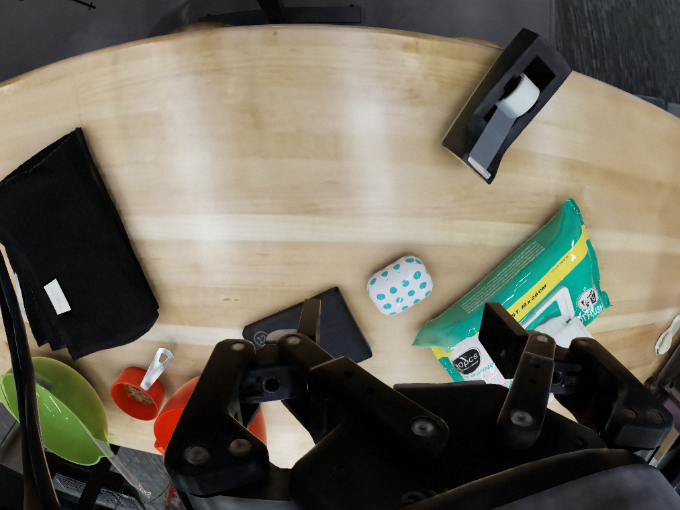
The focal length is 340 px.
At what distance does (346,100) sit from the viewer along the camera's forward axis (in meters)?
0.284

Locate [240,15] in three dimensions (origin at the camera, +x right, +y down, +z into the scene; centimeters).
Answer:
(-35.1, -85.0, 97.1)

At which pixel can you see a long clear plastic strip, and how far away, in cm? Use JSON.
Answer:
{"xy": [134, 483], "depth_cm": 31.1}

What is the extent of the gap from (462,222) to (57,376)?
52.9 cm

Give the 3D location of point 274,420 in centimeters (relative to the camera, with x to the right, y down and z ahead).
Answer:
(-9.0, 22.8, 42.8)

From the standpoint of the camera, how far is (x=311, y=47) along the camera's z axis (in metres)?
0.264

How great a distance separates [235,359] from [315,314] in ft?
0.154

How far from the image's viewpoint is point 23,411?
6.7 cm

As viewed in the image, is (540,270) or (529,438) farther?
(540,270)

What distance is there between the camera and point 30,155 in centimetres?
27.3

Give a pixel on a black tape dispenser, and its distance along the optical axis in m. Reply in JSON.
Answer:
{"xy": [491, 129], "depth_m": 0.242}

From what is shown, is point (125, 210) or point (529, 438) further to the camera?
point (125, 210)

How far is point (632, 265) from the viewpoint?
367 mm

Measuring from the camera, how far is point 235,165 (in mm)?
301

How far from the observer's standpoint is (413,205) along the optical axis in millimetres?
324

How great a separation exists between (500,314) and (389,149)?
0.205 meters

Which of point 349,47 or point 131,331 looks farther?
point 131,331

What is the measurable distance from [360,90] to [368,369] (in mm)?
309

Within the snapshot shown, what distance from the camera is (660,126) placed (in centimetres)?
29.1

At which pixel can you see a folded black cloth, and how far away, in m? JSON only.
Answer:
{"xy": [67, 271], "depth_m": 0.298}

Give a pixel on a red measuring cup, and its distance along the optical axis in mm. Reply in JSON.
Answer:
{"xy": [143, 412], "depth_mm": 391}
